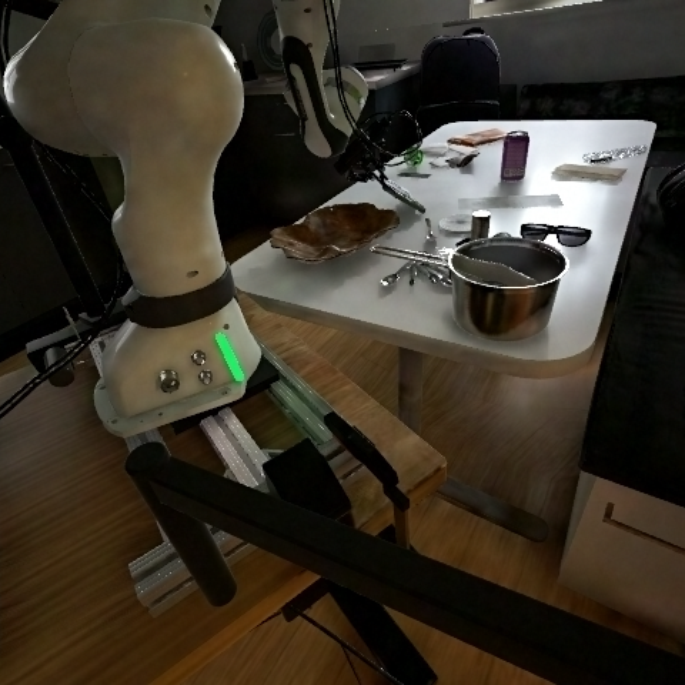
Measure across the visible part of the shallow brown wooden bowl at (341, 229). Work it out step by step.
True span ≈ 30.8 cm
Edges: (272, 247), (398, 215)
Apparent span = √((398 - 272)² + (247 - 215)²) = 130 px
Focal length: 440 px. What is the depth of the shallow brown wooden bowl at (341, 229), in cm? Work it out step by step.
Depth = focal length · true span / apparent span = 440 · 30.8 / 130 = 104.2 cm
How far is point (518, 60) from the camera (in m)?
2.30
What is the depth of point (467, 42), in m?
2.14
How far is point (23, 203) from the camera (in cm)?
214.5
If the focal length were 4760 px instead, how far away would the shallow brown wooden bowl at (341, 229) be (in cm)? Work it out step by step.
Depth = focal length · true span / apparent span = 4760 · 30.8 / 130 = 1127.8 cm
